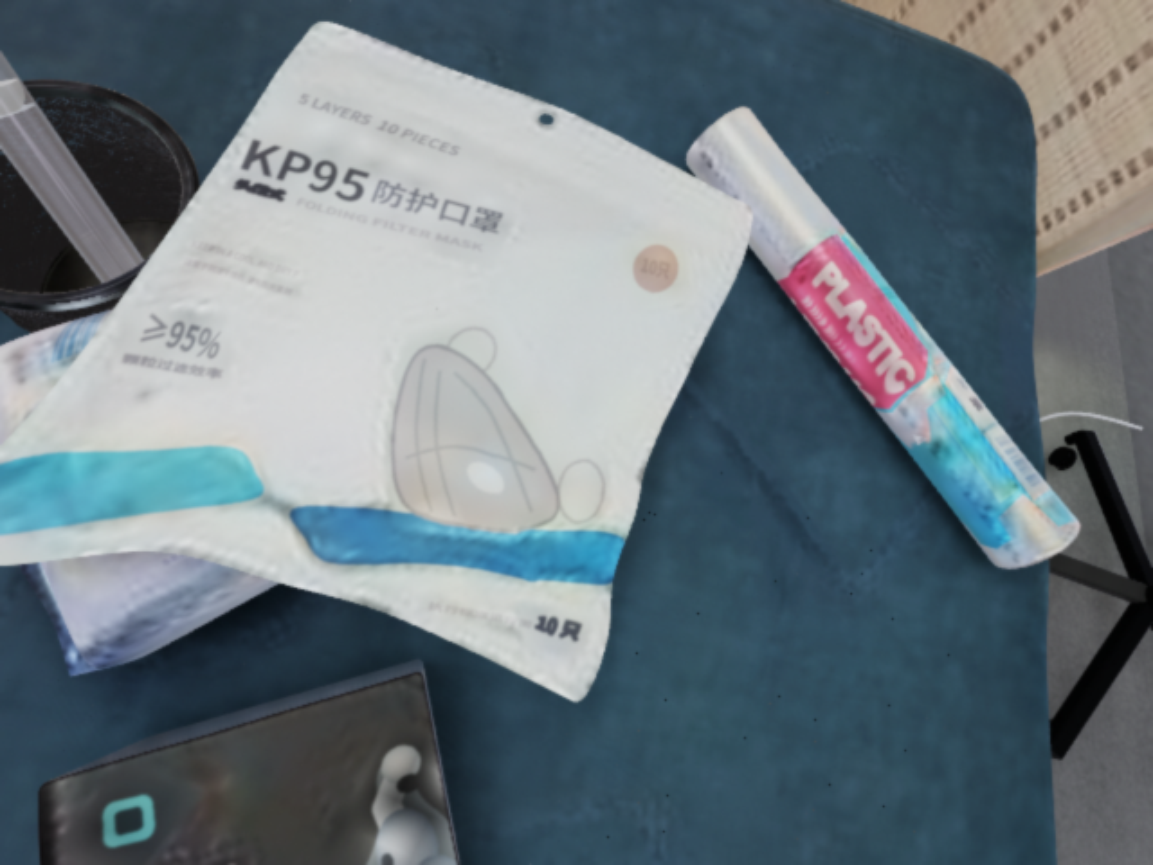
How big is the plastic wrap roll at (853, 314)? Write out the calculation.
Physical size ~ 28.8 cm
Opposite edges: (706, 129), (1048, 558)
Apparent size = sqrt((1048 - 706)**2 + (558 - 129)**2) = 549 px
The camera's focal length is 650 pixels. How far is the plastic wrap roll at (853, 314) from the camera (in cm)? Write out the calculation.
Distance = focal length * physical size / apparent size = 650 * 28.8 / 549 = 34.1 cm
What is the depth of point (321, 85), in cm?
24.7
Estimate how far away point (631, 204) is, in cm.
26.6
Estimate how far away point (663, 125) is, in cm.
40.0
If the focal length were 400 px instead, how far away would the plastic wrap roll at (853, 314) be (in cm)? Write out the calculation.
Distance = focal length * physical size / apparent size = 400 * 28.8 / 549 = 21.0 cm
